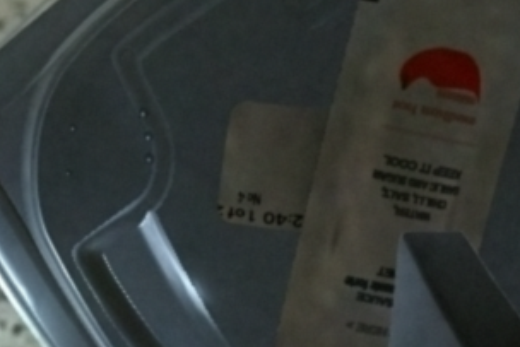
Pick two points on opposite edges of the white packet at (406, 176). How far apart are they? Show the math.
True span ≈ 3.9 cm
Opposite edges: (318, 154), (492, 199)
Span in the image = √((492 - 318)² + (199 - 154)²) = 180 px
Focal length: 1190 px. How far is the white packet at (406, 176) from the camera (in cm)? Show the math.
Depth = focal length × true span / span in the image = 1190 × 3.9 / 180 = 25.8 cm
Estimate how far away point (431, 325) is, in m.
0.12
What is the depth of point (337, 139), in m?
0.24
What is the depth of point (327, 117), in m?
0.24
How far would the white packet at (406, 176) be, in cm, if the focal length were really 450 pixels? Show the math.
Depth = focal length × true span / span in the image = 450 × 3.9 / 180 = 9.8 cm
